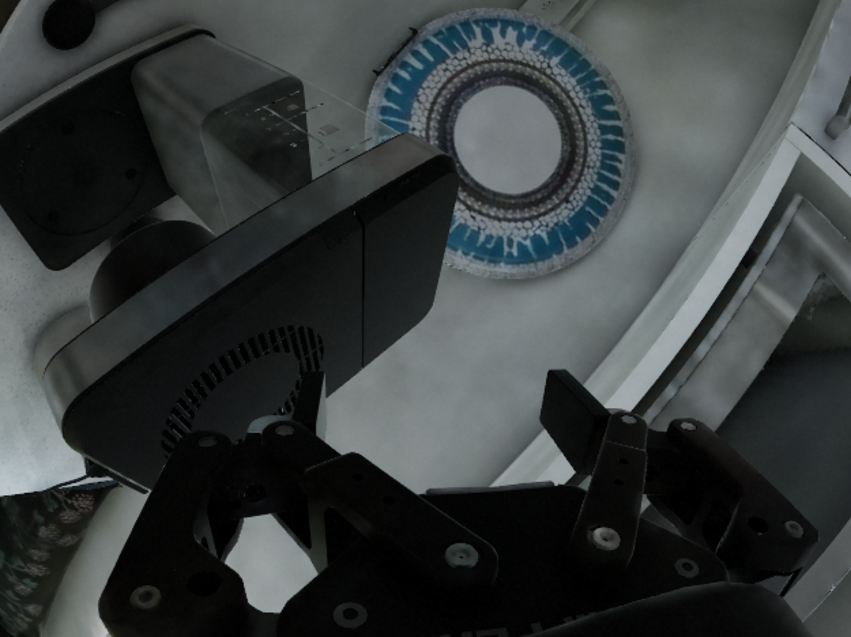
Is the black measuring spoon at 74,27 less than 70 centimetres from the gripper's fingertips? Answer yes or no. Yes.
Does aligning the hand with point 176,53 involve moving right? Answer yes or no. No.
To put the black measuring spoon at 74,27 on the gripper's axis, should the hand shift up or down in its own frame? It's up.
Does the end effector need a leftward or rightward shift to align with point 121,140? Going by the photo, left.
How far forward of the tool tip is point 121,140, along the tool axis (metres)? Close to 0.271 metres.
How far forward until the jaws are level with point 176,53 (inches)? 9.6 inches ahead.
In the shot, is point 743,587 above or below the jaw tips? In the shot, point 743,587 is below the jaw tips.
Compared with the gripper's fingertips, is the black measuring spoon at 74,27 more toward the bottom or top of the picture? The black measuring spoon at 74,27 is closer to the top edge than the gripper's fingertips.
